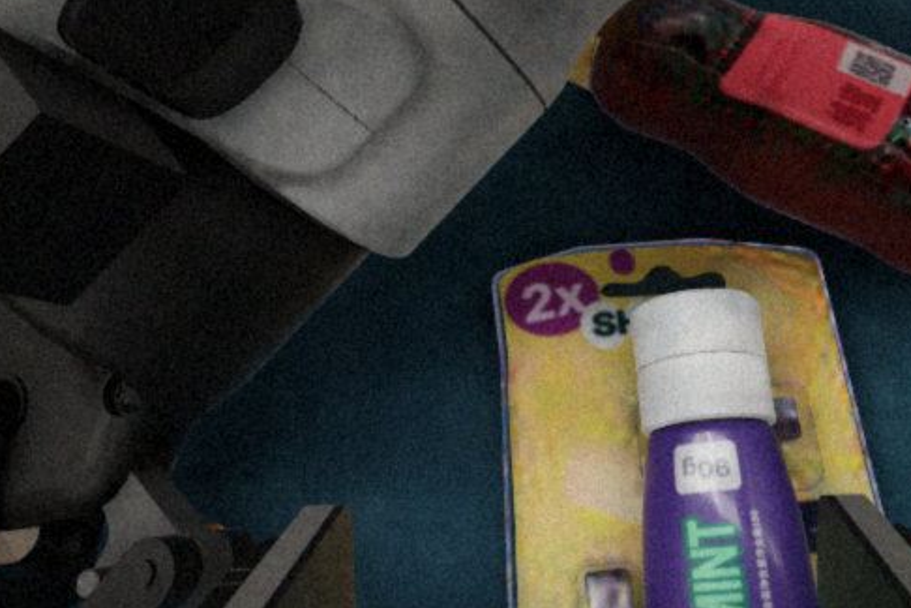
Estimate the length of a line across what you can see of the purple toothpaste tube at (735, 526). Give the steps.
Actual span ≈ 3.6 cm
Opposite edges: (641, 531), (803, 524)
Apparent span = √((803 − 641)² + (531 − 524)²) = 162 px
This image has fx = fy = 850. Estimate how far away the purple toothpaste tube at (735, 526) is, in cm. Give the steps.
Depth = focal length × actual span ÷ apparent span = 850 × 3.6 ÷ 162 = 18.9 cm
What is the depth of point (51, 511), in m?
0.164
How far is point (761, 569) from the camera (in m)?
0.181
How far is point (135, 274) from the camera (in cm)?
15.2
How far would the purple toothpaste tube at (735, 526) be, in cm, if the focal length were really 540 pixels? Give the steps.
Depth = focal length × actual span ÷ apparent span = 540 × 3.6 ÷ 162 = 12.0 cm
